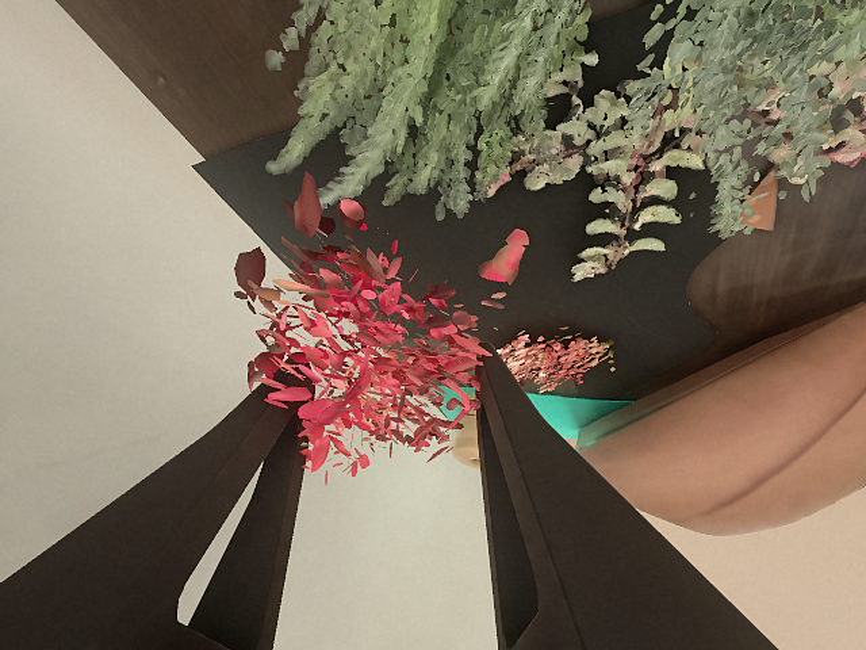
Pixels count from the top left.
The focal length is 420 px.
The TCP must translate sideways to align with the green foliage at (788, 35), by nine centimetres to the right.
